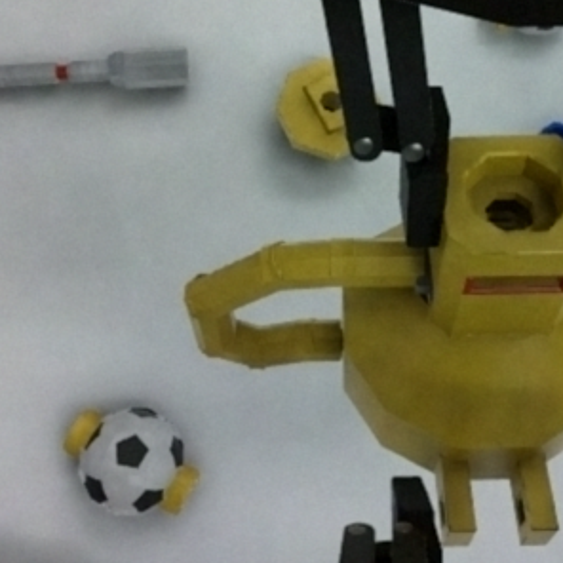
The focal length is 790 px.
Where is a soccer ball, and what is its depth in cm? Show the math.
Position in the image: (122, 478)
Edge pixels: (85, 487), (178, 437)
Size in pixels = √((178 − 85)² + (487 − 437)²) = 106 px
True size ≈ 4.2 cm
Depth = focal length × true size / size in pixels = 790 × 4.2 / 106 = 31.3 cm
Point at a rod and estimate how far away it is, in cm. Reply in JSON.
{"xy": [141, 73], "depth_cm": 37.8}
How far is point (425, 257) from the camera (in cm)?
18.7
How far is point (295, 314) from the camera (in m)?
0.367
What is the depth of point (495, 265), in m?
0.161
